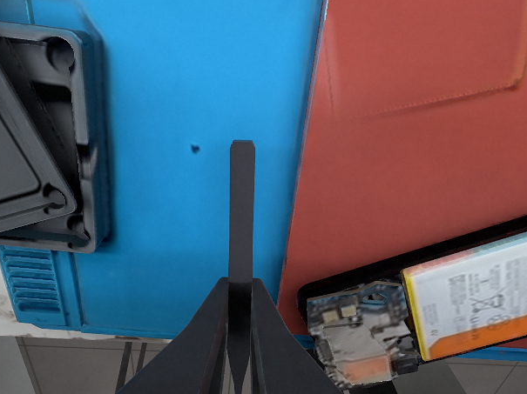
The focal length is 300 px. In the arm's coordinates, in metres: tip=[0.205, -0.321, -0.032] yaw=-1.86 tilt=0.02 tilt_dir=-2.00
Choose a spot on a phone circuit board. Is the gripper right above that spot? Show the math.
Phone circuit board: at (341, 331)
Going straight down, the gripper lands at: (241, 234)
Gap right in the image ≈ 0.047 m
Gap up in the image ≈ -0.040 m
Image right, in the arm's axes = (cos(yaw), sin(yaw)) = (cos(-1.86), sin(-1.86)) = (-0.285, -0.958)
Image up, in the arm's axes = (-sin(yaw), cos(yaw)) = (0.958, -0.285)
Move = gap right × image right + gap up × image up = 0.047 × (-0.285, -0.958) + (-0.040) × (0.958, -0.285) = (-0.052, -0.034) m
Target = tip + move = (0.205, -0.321) + (-0.052, -0.034) = (0.153, -0.355) m
Length of the move = √((-0.052)² + (-0.034)²) = 0.062 m
Lined up (within 0.02 m)? 0.062 ≥ 0.02, so no
